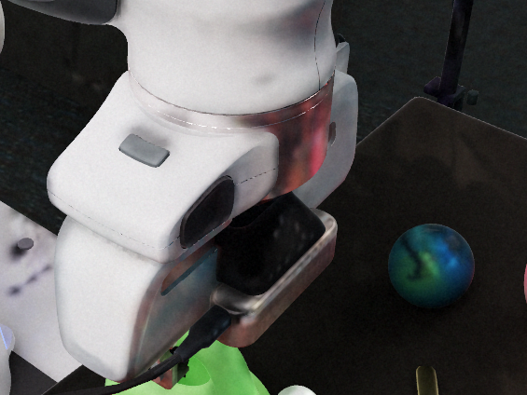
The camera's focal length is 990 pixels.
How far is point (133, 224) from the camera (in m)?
0.379
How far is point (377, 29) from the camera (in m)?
2.182
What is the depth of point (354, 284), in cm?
76.8
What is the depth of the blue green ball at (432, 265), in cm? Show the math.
Physical span: about 6.2 cm
Endpoints: (388, 265), (474, 265)
Span in pixels = 474 - 388 = 86 px
Depth = focal length * physical span / span in pixels = 990 * 6.2 / 86 = 71.4 cm
